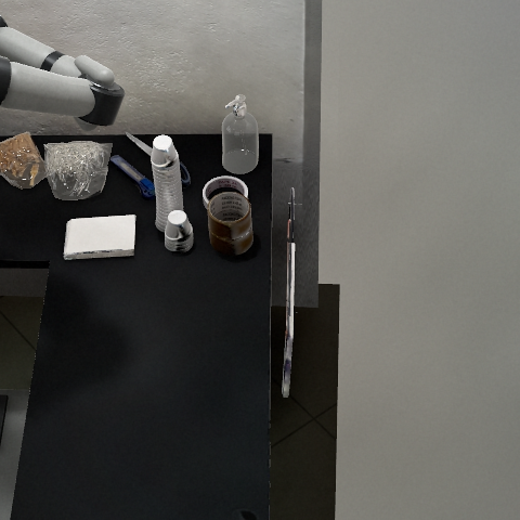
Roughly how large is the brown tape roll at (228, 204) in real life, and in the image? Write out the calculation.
Real span: about 9.7 cm
Edge pixels: (229, 192), (229, 239)
Span in pixels = 239 - 192 = 47 px
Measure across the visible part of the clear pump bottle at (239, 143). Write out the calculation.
Real span: about 7.4 cm
Edge pixels: (222, 143), (258, 143)
Span in pixels = 258 - 222 = 36 px
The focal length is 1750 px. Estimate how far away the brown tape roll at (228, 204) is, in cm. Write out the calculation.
Depth = focal length * real span / span in pixels = 1750 * 9.7 / 47 = 361.2 cm
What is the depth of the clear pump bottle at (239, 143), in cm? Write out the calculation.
Depth = focal length * real span / span in pixels = 1750 * 7.4 / 36 = 359.7 cm
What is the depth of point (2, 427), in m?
3.706
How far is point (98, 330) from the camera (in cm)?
334.3
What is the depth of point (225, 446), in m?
3.141
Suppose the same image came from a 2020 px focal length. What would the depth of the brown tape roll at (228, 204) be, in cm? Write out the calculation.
Depth = focal length * real span / span in pixels = 2020 * 9.7 / 47 = 416.9 cm
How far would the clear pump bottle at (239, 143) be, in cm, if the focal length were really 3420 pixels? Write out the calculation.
Depth = focal length * real span / span in pixels = 3420 * 7.4 / 36 = 703.0 cm
